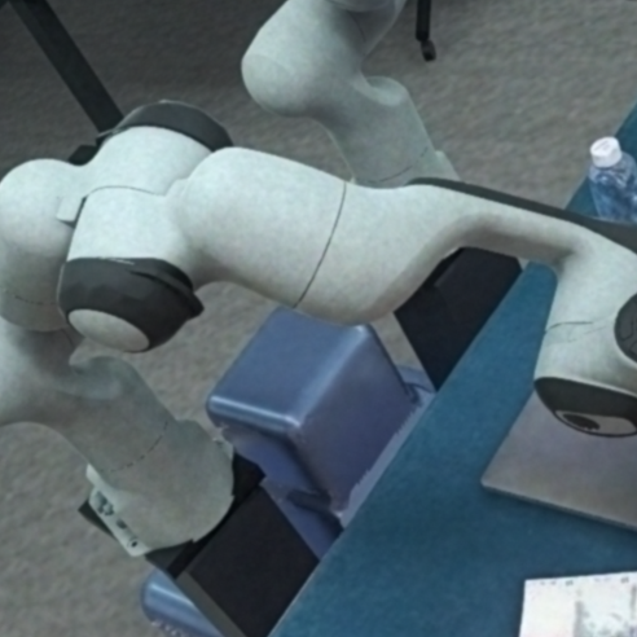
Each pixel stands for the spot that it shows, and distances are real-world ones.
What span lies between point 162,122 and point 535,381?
1.229 ft

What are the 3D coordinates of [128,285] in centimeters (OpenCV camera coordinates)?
(-14.6, -2.5, 93.0)

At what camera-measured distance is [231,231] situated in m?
0.90

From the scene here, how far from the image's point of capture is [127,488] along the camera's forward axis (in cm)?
138.2

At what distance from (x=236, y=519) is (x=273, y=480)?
0.20m

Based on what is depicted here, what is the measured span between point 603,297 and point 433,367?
829 mm

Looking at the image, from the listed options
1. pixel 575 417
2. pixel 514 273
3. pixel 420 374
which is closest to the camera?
pixel 575 417

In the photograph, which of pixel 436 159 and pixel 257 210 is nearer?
pixel 257 210

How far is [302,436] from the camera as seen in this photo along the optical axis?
1512 millimetres

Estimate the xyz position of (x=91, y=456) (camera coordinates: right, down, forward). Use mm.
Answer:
(-257, 156, 1349)

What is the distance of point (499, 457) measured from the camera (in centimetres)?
131.4

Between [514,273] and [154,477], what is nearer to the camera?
[154,477]

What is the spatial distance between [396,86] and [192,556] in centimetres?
63.0

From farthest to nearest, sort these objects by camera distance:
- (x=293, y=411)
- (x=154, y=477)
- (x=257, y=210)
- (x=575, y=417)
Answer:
(x=293, y=411), (x=154, y=477), (x=575, y=417), (x=257, y=210)

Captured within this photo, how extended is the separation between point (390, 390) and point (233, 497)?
293mm

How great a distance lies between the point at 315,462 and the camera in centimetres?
154.2

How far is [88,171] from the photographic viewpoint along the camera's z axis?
1024 millimetres

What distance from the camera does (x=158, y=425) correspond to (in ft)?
4.47

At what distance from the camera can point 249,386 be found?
158.1 centimetres

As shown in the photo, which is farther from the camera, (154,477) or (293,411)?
(293,411)

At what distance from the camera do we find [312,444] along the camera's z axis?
60.07 inches

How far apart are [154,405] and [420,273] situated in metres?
0.52

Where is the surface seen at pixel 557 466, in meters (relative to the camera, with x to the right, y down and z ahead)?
(0.257, 0.159, 1.269)
